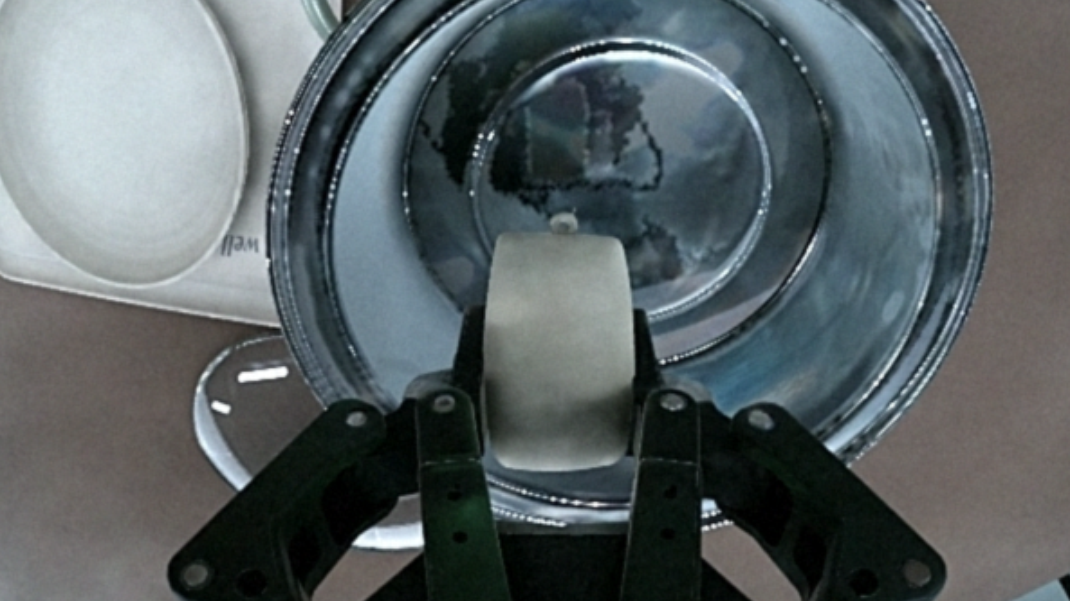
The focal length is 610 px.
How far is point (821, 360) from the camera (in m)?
0.242
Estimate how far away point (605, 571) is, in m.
0.091
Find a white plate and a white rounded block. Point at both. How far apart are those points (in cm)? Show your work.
White plate: at (129, 138), depth: about 28.3 cm
White rounded block: at (545, 406), depth: about 13.4 cm
Difference across the image: about 25.7 cm
Depth difference = 28.3 - 13.4 = 14.9 cm
Straight-line distance = sqrt(difference across the image^2 + depth difference^2) = sqrt(25.7^2 + 14.9^2) = 29.7 cm
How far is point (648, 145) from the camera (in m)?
0.247
